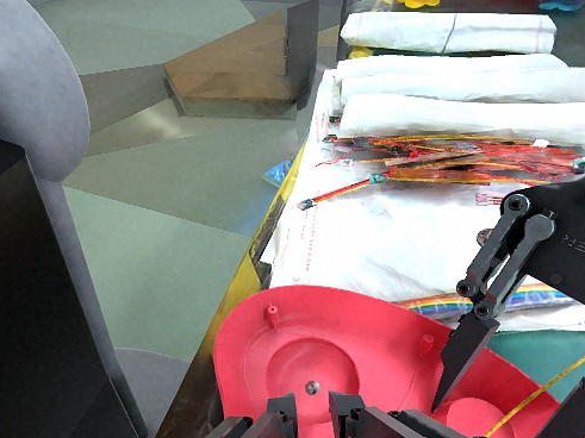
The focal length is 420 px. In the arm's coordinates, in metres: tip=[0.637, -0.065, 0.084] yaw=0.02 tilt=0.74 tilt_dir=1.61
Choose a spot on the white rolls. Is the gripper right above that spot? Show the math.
White rolls: pixel (531, 111)
Where the gripper would land: (310, 417)
Gap right in the picture ≈ 0.235 m
Gap up in the picture ≈ 0.276 m
Picture right, in the arm's axes = (cos(yaw), sin(yaw)) = (cos(0.02), sin(0.02)) = (1.000, 0.020)
Picture up, in the arm's axes = (-sin(yaw), cos(yaw)) = (-0.020, 1.000)
Move = gap right * picture right + gap up * picture up = 0.235 * (1.000, 0.020) + 0.276 * (-0.020, 1.000) = (0.229, 0.281) m
Goal = tip + move = (0.637, -0.065) + (0.229, 0.281) = (0.866, 0.216) m
Distance to move = sqrt(0.229^2 + 0.281^2) = 0.362 m
Lined up (within 0.02 m)? 0.362 >= 0.02, so no
